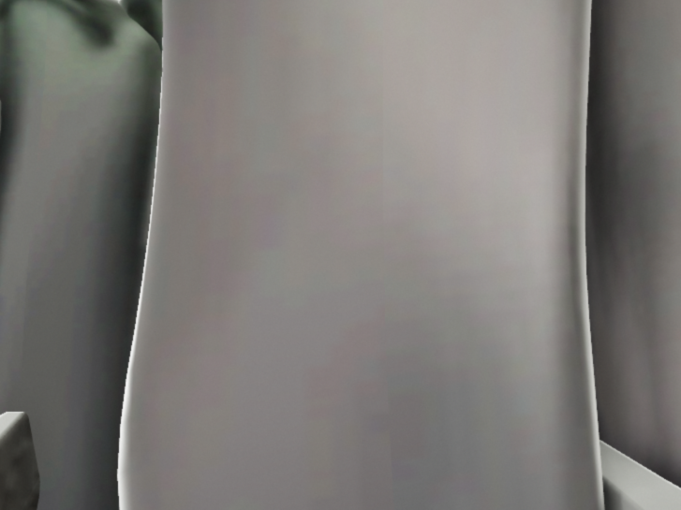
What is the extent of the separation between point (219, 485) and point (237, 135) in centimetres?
3.5

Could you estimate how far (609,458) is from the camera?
92 millimetres

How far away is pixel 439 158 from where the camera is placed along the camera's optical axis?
82mm

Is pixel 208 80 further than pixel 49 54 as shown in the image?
No

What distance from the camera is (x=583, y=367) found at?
0.08 meters

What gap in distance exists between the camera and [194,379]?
0.261 feet

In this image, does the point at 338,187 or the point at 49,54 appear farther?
the point at 49,54

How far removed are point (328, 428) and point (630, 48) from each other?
59 millimetres

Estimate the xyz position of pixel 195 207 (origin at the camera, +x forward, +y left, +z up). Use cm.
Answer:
(8.2, 1.5, 0.5)

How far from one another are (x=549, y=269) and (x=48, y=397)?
0.11 metres

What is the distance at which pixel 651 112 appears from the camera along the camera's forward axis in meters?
0.10

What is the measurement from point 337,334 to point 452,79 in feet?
0.09

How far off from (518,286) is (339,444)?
24 mm

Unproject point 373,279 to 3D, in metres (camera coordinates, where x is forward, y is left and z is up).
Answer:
(0.080, -0.003, -0.002)

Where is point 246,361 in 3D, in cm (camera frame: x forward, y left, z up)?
(7.9, 0.9, -1.0)

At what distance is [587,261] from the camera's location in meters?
0.10

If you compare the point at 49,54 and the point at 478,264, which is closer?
the point at 478,264

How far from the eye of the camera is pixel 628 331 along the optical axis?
0.10 m

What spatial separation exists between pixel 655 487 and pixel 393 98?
1.91 inches

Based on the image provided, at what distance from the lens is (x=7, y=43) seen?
0.17m

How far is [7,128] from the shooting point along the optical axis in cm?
17.0
